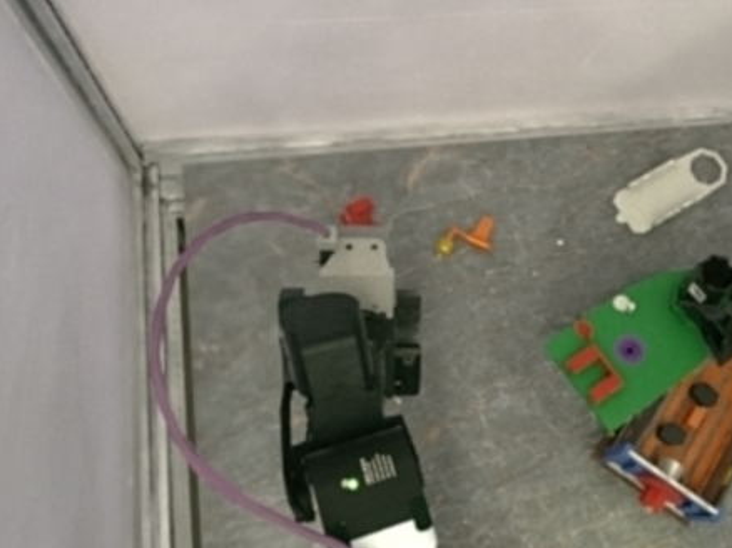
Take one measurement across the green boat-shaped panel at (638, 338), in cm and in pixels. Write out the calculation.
True span ≈ 11.2 cm
Edges: (612, 299), (672, 387)
Apparent span = √((672 − 612)² + (387 − 299)²) = 107 px
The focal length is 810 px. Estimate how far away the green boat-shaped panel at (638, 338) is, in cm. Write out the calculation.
Depth = focal length × true span ÷ apparent span = 810 × 11.2 ÷ 107 = 84.8 cm
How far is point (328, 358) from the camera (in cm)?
53.5
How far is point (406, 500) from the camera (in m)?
0.51
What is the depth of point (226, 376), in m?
0.94
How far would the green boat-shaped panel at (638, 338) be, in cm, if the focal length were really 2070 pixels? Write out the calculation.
Depth = focal length × true span ÷ apparent span = 2070 × 11.2 ÷ 107 = 216.7 cm
